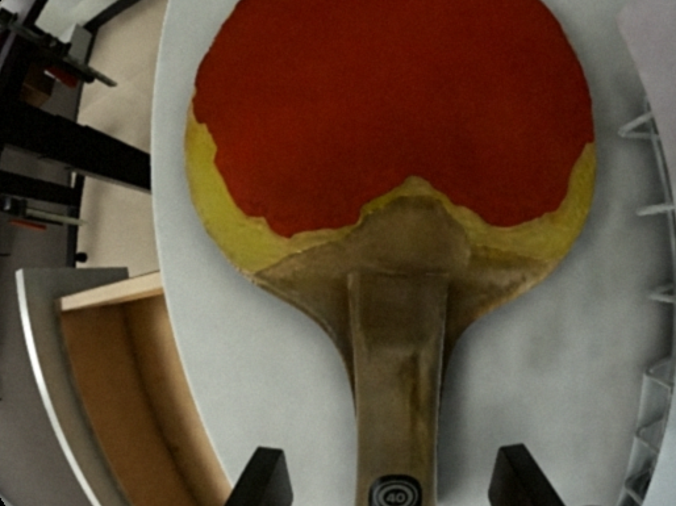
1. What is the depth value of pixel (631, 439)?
99 millimetres from the camera.
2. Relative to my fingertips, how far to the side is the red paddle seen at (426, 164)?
Roughly 10 millimetres to the right for the red paddle seen at (426, 164).
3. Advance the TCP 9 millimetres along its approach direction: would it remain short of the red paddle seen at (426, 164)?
Yes.
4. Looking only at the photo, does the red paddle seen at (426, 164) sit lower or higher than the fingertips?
The red paddle seen at (426, 164) is higher in the photo.
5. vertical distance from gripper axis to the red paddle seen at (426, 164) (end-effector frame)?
You need 84 millimetres up.
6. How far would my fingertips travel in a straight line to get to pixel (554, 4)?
Around 202 millimetres to pixel (554, 4).
